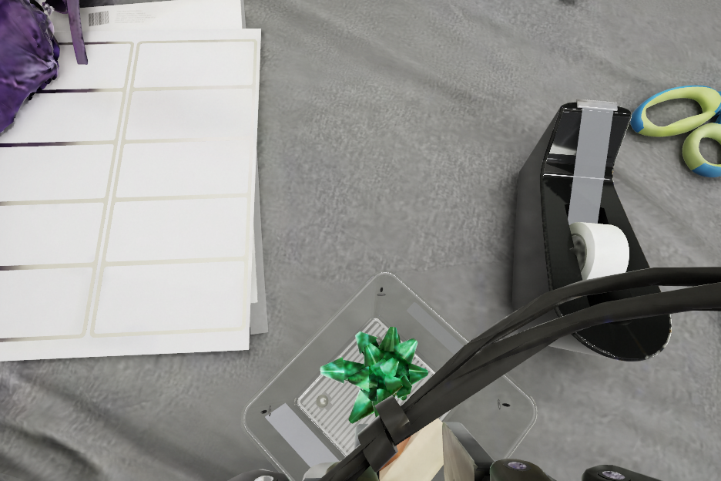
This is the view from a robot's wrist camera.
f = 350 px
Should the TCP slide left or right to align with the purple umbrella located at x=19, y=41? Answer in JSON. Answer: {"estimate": "left"}
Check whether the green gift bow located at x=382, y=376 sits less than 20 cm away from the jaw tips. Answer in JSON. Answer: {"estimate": true}
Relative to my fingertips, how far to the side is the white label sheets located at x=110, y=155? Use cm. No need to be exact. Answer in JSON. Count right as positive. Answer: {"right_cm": -21}
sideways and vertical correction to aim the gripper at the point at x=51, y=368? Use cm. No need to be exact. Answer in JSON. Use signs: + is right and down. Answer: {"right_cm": -22, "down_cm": -2}
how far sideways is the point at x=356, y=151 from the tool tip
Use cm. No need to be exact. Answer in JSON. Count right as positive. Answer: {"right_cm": -2}
